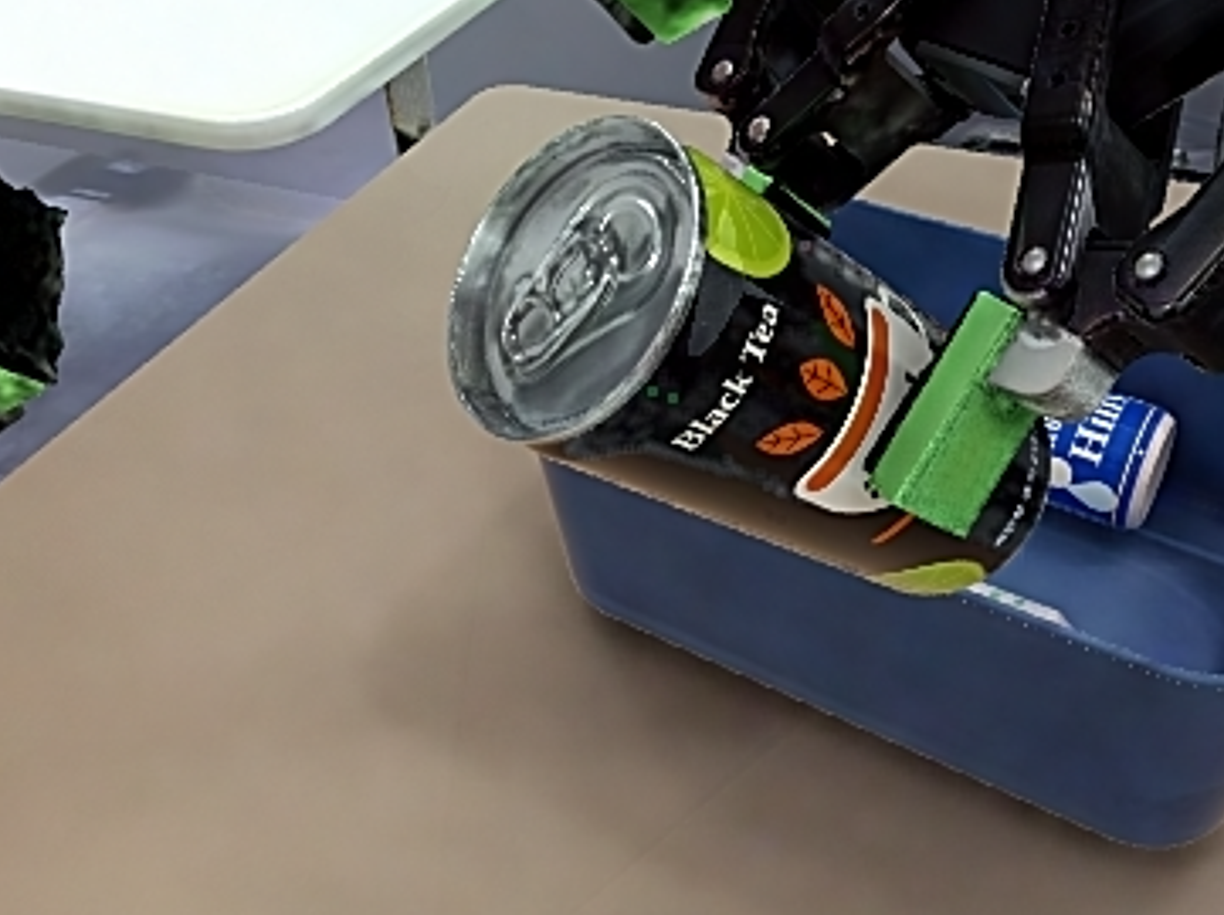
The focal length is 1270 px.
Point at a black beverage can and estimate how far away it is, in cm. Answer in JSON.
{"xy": [652, 381], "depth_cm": 17.7}
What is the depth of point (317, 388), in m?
0.618
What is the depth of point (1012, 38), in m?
0.218
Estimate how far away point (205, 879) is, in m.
0.410
